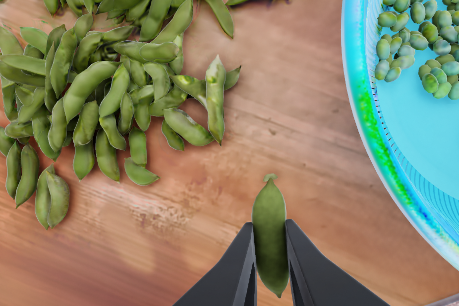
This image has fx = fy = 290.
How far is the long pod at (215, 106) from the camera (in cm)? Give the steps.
Actual size ≈ 5.8 cm
Endpoints: (215, 58), (215, 139)
Size in the image = 139 - 58 = 81 px
Depth = focal length * actual size / size in the image = 290 * 5.8 / 81 = 20.8 cm
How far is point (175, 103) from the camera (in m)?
0.207
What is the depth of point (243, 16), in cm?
21.9
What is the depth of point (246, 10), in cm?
21.9
